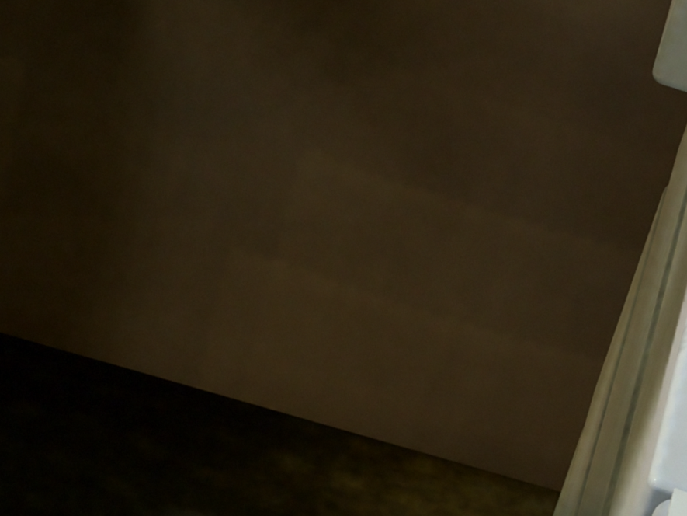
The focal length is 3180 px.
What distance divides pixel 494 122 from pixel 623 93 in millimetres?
49

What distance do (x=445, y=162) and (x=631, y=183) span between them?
0.068m

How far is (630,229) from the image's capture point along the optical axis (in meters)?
1.157

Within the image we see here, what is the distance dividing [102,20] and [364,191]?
115mm

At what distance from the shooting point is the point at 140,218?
1196mm

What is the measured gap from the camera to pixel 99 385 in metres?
1.364

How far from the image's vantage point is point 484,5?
111.4cm

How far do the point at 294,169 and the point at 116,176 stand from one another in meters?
0.069

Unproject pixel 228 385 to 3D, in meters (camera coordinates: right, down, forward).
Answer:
(-0.045, 0.049, 1.234)

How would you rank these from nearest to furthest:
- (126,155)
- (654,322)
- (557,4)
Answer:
(654,322), (557,4), (126,155)

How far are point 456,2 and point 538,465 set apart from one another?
8.16 inches

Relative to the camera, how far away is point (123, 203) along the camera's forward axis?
1.193 metres

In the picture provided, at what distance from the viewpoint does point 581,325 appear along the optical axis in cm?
118.6

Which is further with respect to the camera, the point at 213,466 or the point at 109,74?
the point at 213,466

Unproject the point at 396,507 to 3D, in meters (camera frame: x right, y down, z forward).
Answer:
(0.022, 0.106, 1.342)

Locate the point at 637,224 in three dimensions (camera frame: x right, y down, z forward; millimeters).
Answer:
(107, -12, 1155)

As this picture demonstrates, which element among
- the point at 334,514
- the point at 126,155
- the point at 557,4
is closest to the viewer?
the point at 557,4

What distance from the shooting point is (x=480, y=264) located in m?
1.179

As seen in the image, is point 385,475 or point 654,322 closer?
point 654,322

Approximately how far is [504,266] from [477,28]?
103 mm

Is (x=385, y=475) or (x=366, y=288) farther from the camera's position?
(x=385, y=475)

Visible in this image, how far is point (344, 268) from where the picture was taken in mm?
1191

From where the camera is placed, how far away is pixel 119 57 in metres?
1.155
